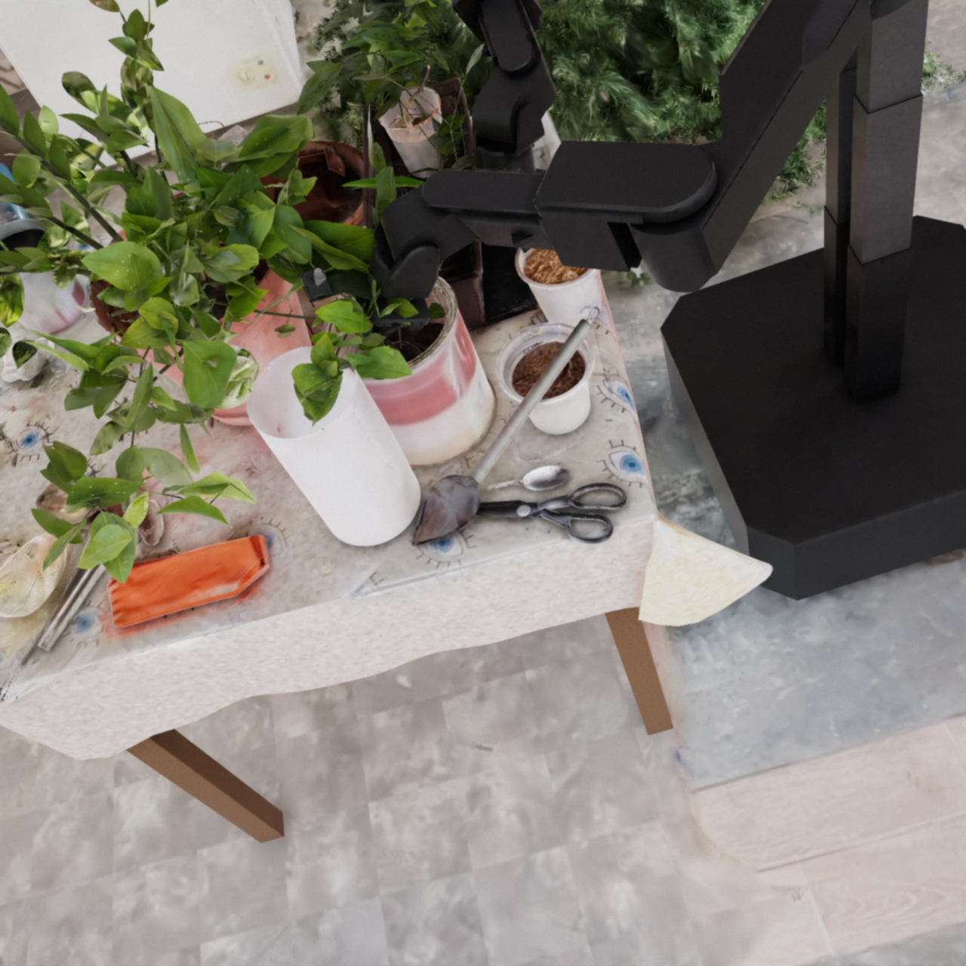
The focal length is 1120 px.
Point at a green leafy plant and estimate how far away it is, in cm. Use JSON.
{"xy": [124, 262], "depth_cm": 111.0}
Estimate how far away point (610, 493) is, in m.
1.35
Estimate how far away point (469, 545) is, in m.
1.36
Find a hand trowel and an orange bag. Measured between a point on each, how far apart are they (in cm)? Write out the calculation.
Hand trowel: at (449, 513), depth ≈ 136.8 cm
Orange bag: at (196, 588), depth ≈ 139.8 cm
Difference in the image plane ≈ 33.0 cm
Depth difference = 139.8 - 136.8 = 3.0 cm
Straight-line distance = √(difference in the image plane² + depth difference²) = √(33.0² + 3.0²) = 33.1 cm
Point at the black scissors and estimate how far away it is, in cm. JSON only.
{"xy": [506, 508], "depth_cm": 136.3}
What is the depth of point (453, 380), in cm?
134.0
